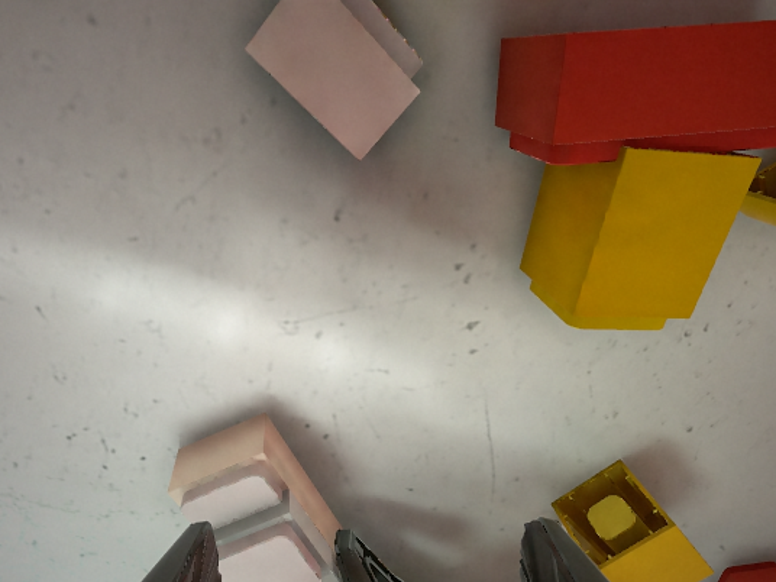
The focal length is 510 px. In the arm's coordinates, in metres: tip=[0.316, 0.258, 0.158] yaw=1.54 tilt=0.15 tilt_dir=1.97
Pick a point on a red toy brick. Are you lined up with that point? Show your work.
Red toy brick: at (750, 62)
Spot straight below the gripper: (333, 362)
Gap right in the picture ~ 0.080 m
Gap up in the picture ~ 0.080 m
Picture right, in the arm's axes = (cos(yaw), sin(yaw)) = (cos(1.54), sin(1.54)) = (0.031, 1.000)
Picture up, in the arm's axes = (-sin(yaw), cos(yaw)) = (-1.000, 0.031)
Move = gap right * picture right + gap up * picture up = 0.080 * (0.031, 1.000) + 0.080 * (-1.000, 0.031) = (-0.078, 0.082) m
Goal = tip + move = (0.316, 0.258) + (-0.078, 0.082) = (0.238, 0.340) m
Length of the move = sqrt((-0.078)**2 + 0.082**2) = 0.113 m
Lined up (within 0.02 m)? 0.113 >= 0.02, so no
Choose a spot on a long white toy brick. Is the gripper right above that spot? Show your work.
Long white toy brick: at (220, 472)
Spot straight below the gripper: (333, 362)
Gap right in the picture ~ -0.035 m
Gap up in the picture ~ -0.023 m
Picture right, in the arm's axes = (cos(yaw), sin(yaw)) = (cos(1.54), sin(1.54)) = (0.031, 1.000)
Picture up, in the arm's axes = (-sin(yaw), cos(yaw)) = (-1.000, 0.031)
Move = gap right * picture right + gap up * picture up = -0.035 * (0.031, 1.000) + (-0.023) * (-1.000, 0.031) = (0.022, -0.036) m
Goal = tip + move = (0.316, 0.258) + (0.022, -0.036) = (0.338, 0.222) m
Length of the move = sqrt(0.022**2 + (-0.036)**2) = 0.042 m
Lined up (within 0.02 m)? 0.042 >= 0.02, so no
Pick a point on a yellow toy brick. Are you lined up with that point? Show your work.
Yellow toy brick: at (647, 258)
Spot straight below the gripper: (333, 362)
Gap right in the picture ~ 0.070 m
Gap up in the picture ~ 0.042 m
Picture right, in the arm's axes = (cos(yaw), sin(yaw)) = (cos(1.54), sin(1.54)) = (0.031, 1.000)
Picture up, in the arm's axes = (-sin(yaw), cos(yaw)) = (-1.000, 0.031)
Move = gap right * picture right + gap up * picture up = 0.070 * (0.031, 1.000) + 0.042 * (-1.000, 0.031) = (-0.040, 0.071) m
Goal = tip + move = (0.316, 0.258) + (-0.040, 0.071) = (0.276, 0.329) m
Length of the move = sqrt((-0.040)**2 + 0.071**2) = 0.081 m
Lined up (within 0.02 m)? 0.081 >= 0.02, so no
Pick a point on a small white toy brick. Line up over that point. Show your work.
Small white toy brick: at (368, 58)
Spot straight below the gripper: (333, 362)
Gap right in the picture ~ 0.007 m
Gap up in the picture ~ 0.082 m
Picture right, in the arm's axes = (cos(yaw), sin(yaw)) = (cos(1.54), sin(1.54)) = (0.031, 1.000)
Picture up, in the arm's axes = (-sin(yaw), cos(yaw)) = (-1.000, 0.031)
Move = gap right * picture right + gap up * picture up = 0.007 * (0.031, 1.000) + 0.082 * (-1.000, 0.031) = (-0.082, 0.010) m
Goal = tip + move = (0.316, 0.258) + (-0.082, 0.010) = (0.234, 0.268) m
Length of the move = sqrt((-0.082)**2 + 0.010**2) = 0.083 m
Already lined up (within 0.02 m)? 0.083 >= 0.02, so no
